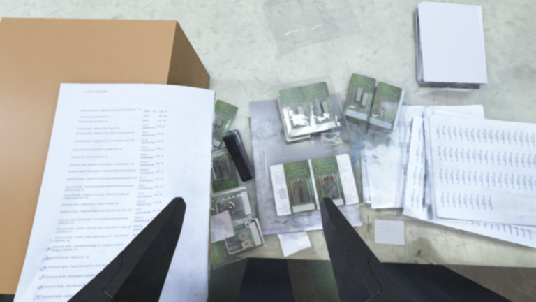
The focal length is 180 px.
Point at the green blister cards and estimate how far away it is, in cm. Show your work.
Location: (318, 110)
Edges: (305, 79), (317, 157)
Size in the image = √((317 - 305)² + (157 - 79)²) = 79 px
True size ≈ 17.3 cm
Depth = focal length × true size / size in the image = 180 × 17.3 / 79 = 39.4 cm
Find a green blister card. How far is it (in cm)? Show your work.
Location: (296, 198)
Edges: (295, 161), (304, 212)
Size in the image = √((304 - 295)² + (212 - 161)²) = 52 px
True size ≈ 10.6 cm
Depth = focal length × true size / size in the image = 180 × 10.6 / 52 = 36.7 cm
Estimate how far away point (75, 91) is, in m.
0.251
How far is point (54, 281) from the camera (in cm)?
20.9
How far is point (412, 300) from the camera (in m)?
0.065
